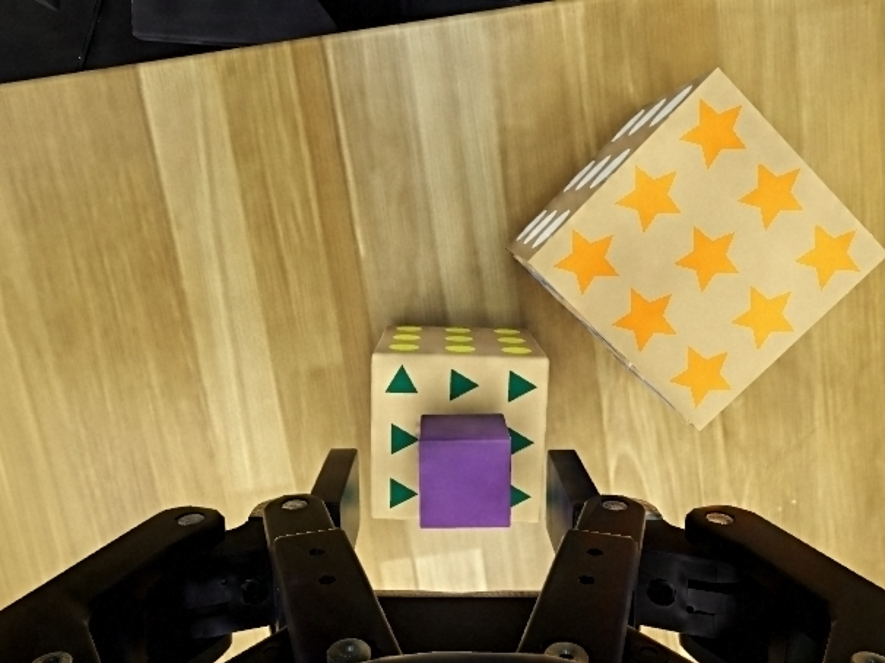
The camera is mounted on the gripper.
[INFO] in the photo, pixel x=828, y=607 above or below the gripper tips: Below
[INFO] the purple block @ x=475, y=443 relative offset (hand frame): Right: 0.2 in; up: 0.3 in; forward: 0.3 in
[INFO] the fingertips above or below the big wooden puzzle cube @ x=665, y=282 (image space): Below
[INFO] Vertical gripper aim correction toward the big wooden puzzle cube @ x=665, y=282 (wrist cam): Up
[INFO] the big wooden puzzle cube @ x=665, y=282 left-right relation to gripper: Right
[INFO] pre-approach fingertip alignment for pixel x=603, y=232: Right: 1.6 in; up: 2.5 in
